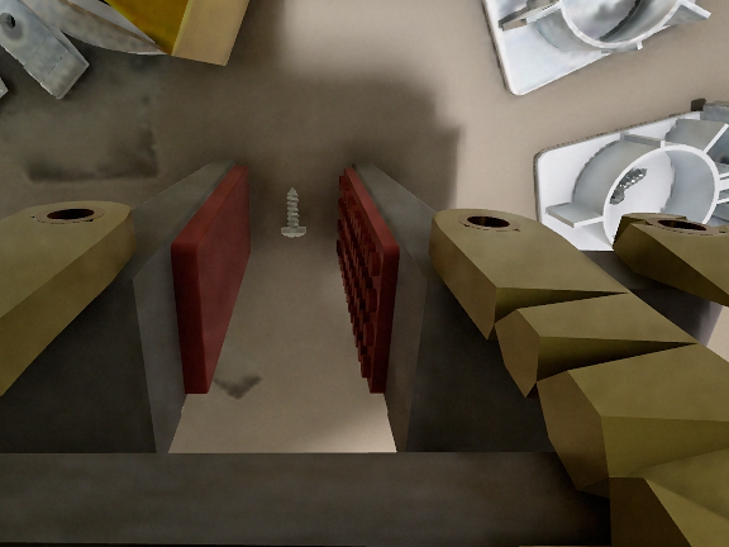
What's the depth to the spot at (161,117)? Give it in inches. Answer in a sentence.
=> The range from the camera to the spot at (161,117) is 3.9 inches.
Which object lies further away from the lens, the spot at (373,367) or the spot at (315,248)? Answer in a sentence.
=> Depth comparison of the spot at (373,367) and the spot at (315,248): the farther is the spot at (315,248).
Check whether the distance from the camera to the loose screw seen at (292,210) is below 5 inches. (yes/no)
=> yes
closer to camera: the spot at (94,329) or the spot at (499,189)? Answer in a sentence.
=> For the spot at (94,329) versus the spot at (499,189), closer to the camera is the spot at (94,329).
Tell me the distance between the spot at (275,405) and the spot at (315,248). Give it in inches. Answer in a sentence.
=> Measured in 3D, the distance from the spot at (275,405) to the spot at (315,248) is 2.0 inches.
